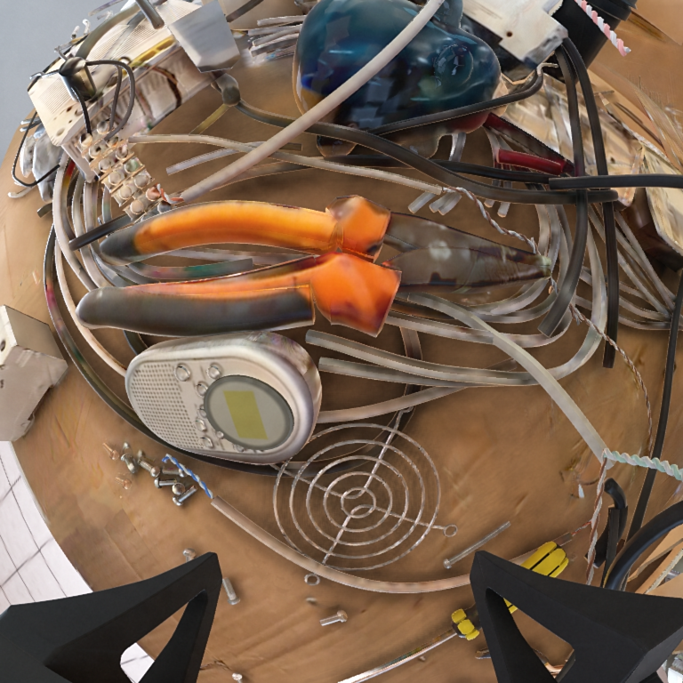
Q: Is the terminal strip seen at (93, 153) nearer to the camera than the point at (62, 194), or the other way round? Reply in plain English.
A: Closer: the terminal strip seen at (93, 153)
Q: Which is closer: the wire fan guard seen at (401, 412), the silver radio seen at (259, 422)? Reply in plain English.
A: The silver radio is closer.
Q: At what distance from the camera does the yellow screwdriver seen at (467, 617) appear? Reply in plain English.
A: 11.9 cm.
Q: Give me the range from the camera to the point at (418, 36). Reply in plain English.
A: Somewhere near 12.5 cm.
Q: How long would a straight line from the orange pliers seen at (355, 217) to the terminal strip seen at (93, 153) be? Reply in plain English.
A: Looks like 13.0 cm.
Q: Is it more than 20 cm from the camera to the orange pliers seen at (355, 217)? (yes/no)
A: No.
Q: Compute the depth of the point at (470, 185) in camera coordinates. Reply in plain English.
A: Around 14.1 cm.
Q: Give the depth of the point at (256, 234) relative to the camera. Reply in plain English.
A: About 12.5 cm.
